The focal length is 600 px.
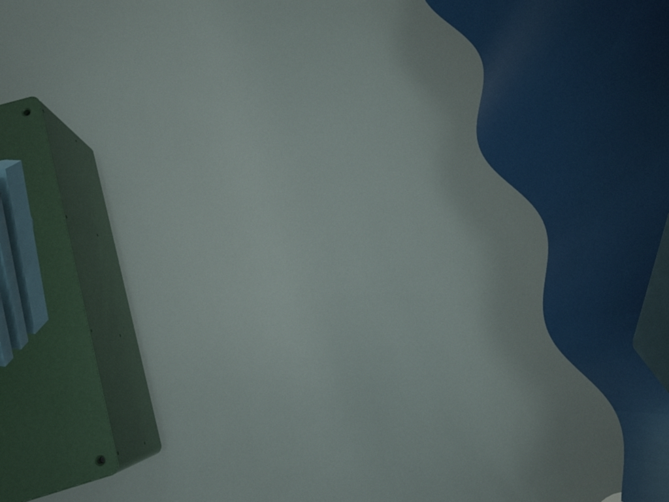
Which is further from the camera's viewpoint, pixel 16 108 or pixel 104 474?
pixel 16 108

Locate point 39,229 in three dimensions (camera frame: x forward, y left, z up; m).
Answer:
(0.785, 0.384, 0.028)

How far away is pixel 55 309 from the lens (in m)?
0.765

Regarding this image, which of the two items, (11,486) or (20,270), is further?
(11,486)

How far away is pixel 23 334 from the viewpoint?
0.269ft

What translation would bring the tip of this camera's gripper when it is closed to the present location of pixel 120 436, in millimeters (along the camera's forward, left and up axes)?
(677, 270, -232)

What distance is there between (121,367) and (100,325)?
0.073 metres

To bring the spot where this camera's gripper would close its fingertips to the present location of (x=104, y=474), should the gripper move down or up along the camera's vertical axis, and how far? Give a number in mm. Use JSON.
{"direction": "down", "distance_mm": 268}

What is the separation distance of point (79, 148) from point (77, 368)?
364 mm

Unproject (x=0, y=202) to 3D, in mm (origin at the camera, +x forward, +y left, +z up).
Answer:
(75, 41, 6)

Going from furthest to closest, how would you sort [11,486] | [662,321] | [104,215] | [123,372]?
[104,215]
[123,372]
[11,486]
[662,321]

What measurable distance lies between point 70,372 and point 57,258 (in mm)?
147

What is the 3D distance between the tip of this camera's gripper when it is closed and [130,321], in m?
0.917

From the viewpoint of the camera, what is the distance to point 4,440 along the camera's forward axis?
0.733m

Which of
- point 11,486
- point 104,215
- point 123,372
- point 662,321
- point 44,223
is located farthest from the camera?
point 104,215

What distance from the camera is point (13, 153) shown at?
805 millimetres

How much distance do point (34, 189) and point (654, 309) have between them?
2.765 ft

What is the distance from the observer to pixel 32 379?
748 millimetres

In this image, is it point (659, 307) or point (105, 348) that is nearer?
point (659, 307)

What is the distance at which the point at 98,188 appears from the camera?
976 mm

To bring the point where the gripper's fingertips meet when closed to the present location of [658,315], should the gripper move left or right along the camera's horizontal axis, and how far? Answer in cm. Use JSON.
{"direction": "right", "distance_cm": 4.3}

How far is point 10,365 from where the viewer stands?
29.57 inches

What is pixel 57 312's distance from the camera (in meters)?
0.764

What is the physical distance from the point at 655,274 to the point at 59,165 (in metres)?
0.860

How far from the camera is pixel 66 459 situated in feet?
2.394

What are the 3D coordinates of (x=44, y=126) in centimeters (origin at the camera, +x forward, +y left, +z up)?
(81.4, 39.1, 16.8)
